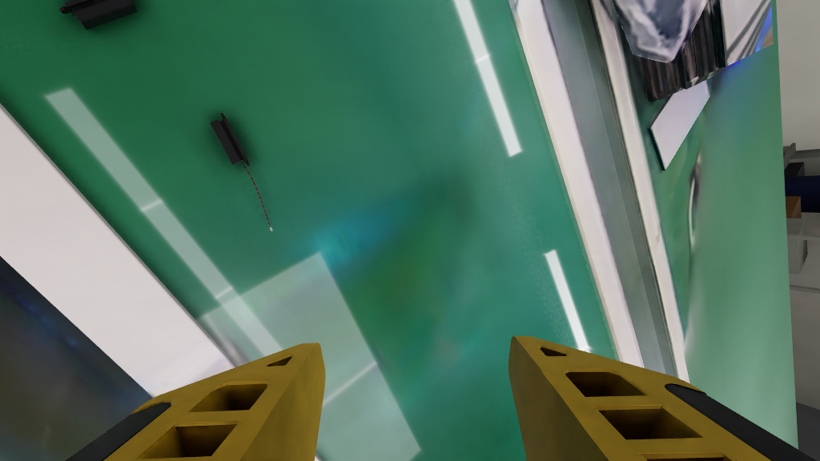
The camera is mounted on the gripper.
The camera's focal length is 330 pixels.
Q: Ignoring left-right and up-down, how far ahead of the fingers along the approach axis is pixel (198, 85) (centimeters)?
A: 14.2 centimetres.
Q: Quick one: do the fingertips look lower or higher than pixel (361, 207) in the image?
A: Lower.
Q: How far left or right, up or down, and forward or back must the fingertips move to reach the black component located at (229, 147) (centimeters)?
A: Left: 10.7 centimetres / up: 3.0 centimetres / forward: 12.8 centimetres.
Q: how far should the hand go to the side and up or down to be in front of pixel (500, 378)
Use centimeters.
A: Right: 9.5 centimetres / down: 22.2 centimetres.
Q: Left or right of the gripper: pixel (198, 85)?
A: Left.
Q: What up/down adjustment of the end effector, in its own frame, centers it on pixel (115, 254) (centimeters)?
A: Down: 1.6 centimetres.
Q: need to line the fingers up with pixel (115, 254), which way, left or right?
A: Left.
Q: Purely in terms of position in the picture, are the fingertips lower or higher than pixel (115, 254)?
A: Lower.
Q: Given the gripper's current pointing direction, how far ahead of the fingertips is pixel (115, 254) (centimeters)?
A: 8.4 centimetres.
